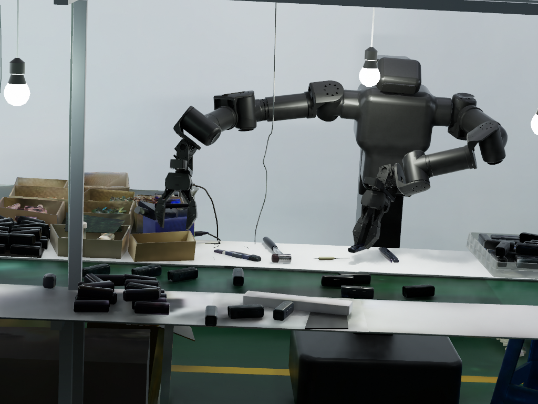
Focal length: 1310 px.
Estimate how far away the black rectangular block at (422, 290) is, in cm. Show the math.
Actual size ≈ 9.7 cm
Edge pixels: (402, 292), (434, 290)
Apparent size = sqrt((434 - 402)^2 + (292 - 290)^2) = 32 px
Depth = focal length * actual size / apparent size = 1310 * 9.7 / 32 = 397.1 cm
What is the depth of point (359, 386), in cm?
456.7
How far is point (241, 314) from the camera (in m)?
3.537
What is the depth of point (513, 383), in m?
4.951
